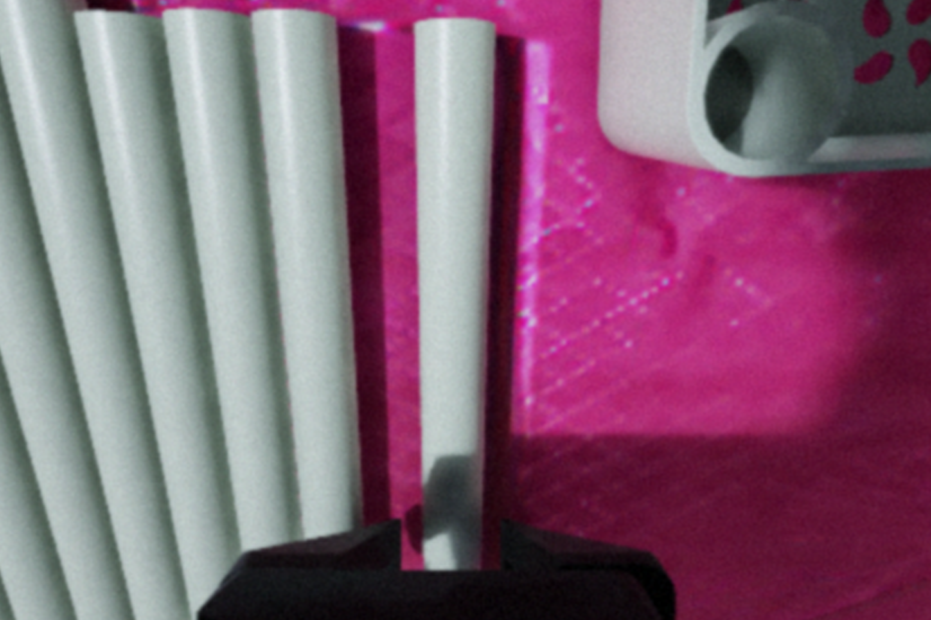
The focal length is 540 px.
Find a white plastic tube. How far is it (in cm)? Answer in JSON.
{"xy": [438, 59], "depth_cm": 11.2}
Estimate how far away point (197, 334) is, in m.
0.136
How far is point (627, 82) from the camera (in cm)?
10.8
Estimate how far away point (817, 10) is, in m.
0.078
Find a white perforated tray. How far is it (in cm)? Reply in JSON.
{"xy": [783, 68], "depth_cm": 9.3}
